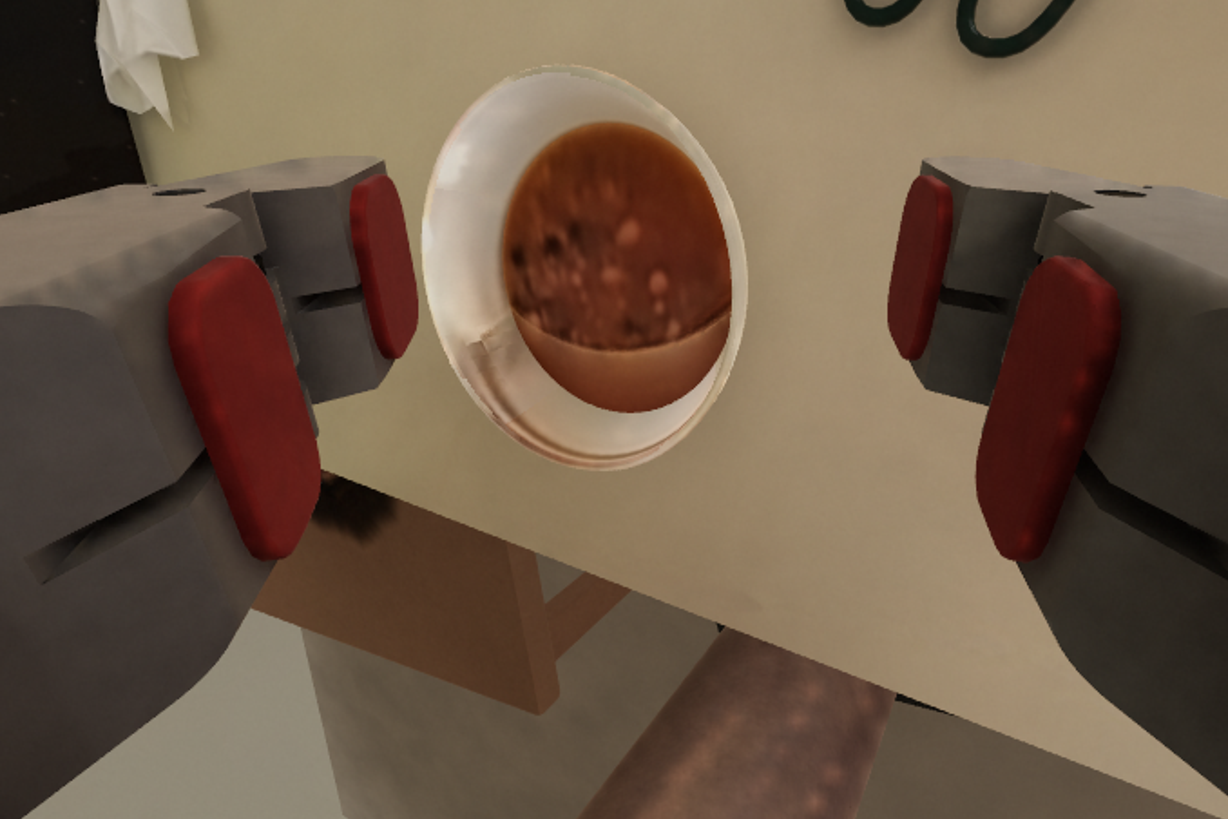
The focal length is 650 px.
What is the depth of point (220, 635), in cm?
6.3
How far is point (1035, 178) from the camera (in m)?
0.107
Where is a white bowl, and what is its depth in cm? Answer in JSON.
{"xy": [564, 205], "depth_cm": 27.4}
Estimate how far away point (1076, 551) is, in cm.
6.0
